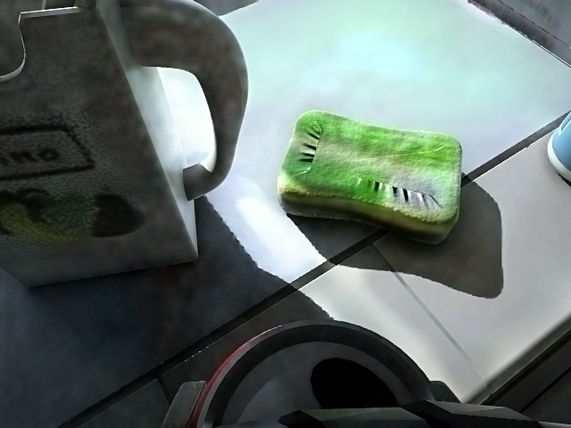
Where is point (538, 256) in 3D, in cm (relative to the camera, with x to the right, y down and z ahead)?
(16.7, 2.8, 28.8)

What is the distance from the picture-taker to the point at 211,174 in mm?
259

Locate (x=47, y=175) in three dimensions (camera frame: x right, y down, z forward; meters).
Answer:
(-0.104, -0.017, 0.191)

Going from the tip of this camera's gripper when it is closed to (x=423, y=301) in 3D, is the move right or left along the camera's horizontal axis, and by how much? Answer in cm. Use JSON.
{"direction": "right", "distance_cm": 7.8}

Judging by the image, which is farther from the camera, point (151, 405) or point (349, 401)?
point (151, 405)

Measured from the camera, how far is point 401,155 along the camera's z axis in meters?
0.300

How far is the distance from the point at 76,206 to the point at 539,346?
270 millimetres

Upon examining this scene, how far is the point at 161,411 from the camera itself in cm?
24.0

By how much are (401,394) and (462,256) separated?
210 mm

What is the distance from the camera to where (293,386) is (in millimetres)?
100

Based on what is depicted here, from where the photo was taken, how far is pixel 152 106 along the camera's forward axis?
20.0 cm

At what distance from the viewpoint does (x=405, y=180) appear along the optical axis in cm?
28.9

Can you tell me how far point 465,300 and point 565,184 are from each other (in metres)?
0.127

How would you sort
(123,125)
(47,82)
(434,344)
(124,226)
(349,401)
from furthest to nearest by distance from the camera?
(434,344) → (124,226) → (123,125) → (47,82) → (349,401)

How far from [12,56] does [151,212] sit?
3.91 inches

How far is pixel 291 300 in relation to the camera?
0.272 m

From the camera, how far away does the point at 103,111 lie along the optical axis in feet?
0.545

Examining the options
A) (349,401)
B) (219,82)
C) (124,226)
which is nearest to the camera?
(349,401)

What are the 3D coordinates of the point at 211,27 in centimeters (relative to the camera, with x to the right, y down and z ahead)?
(-3.1, -7.7, 18.0)

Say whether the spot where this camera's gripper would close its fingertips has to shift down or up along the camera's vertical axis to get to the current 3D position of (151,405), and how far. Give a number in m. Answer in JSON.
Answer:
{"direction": "down", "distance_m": 0.047}

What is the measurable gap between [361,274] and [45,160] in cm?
18.9

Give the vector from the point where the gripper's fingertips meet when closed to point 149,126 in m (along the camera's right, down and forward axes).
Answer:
(-0.067, -0.097, 0.050)

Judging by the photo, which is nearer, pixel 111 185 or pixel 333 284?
pixel 111 185

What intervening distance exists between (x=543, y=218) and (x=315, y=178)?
0.162 metres

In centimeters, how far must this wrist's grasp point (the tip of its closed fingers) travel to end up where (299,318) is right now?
13.0

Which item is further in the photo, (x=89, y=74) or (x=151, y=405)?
(x=151, y=405)

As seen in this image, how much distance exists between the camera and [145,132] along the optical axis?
0.595 ft
